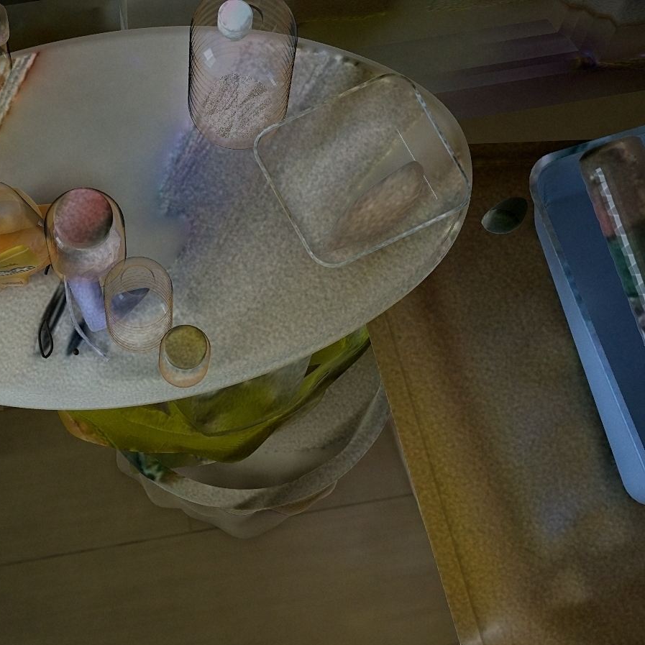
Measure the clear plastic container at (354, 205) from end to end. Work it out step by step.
Actual size: about 14.8 cm
Edge pixels: (282, 207), (441, 132)
Size in pixels = sqrt((441 - 282)^2 + (207 - 132)^2) = 176 px
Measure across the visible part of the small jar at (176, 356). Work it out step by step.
Actual size: about 4.2 cm
Edge pixels: (158, 356), (209, 356)
Size in pixels = 209 - 158 = 51 px
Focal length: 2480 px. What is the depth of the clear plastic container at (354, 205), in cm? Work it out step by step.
Depth = focal length * actual size / size in pixels = 2480 * 14.8 / 176 = 208.5 cm
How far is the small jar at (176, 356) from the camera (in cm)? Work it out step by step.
Depth = focal length * actual size / size in pixels = 2480 * 4.2 / 51 = 204.2 cm
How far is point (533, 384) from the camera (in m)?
2.37
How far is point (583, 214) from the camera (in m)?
2.41
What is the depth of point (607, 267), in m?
2.40
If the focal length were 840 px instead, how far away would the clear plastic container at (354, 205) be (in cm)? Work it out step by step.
Depth = focal length * actual size / size in pixels = 840 * 14.8 / 176 = 70.6 cm
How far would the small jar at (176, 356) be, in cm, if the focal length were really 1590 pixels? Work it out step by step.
Depth = focal length * actual size / size in pixels = 1590 * 4.2 / 51 = 130.9 cm
